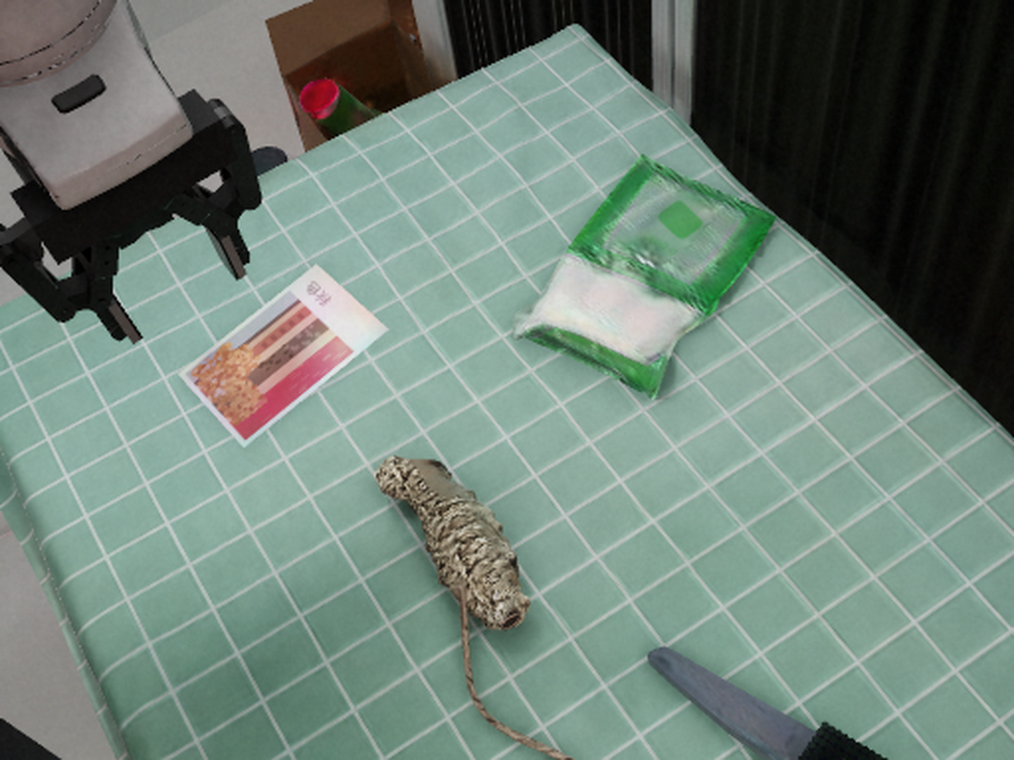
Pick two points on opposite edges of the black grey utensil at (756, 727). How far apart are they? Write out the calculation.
Physical size ~ 2.9 cm
Opposite edges: (747, 747), (768, 704)
Size in the image = sqrt((768 - 747)**2 + (747 - 704)**2) = 48 px
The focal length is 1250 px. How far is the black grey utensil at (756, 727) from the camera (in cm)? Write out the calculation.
Distance from the camera = focal length * physical size / size in the image = 1250 * 2.9 / 48 = 75.5 cm
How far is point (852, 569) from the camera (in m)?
0.822
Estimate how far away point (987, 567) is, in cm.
81.1
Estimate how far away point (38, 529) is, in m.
0.912
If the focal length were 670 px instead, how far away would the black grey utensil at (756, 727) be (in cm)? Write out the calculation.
Distance from the camera = focal length * physical size / size in the image = 670 * 2.9 / 48 = 40.5 cm
